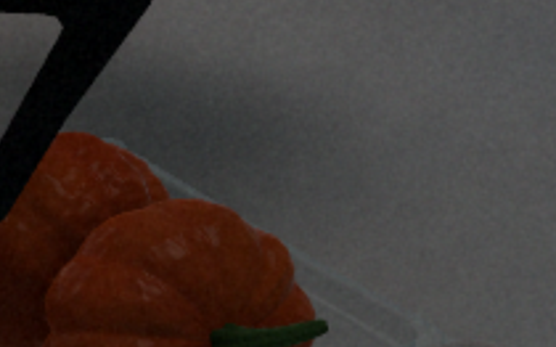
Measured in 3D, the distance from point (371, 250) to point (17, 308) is 0.2 m.
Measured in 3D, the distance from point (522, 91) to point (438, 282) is 0.2 m.
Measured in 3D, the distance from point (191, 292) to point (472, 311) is 0.2 m.
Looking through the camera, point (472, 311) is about 1.8 m away.
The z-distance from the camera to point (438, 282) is 1.8 m.
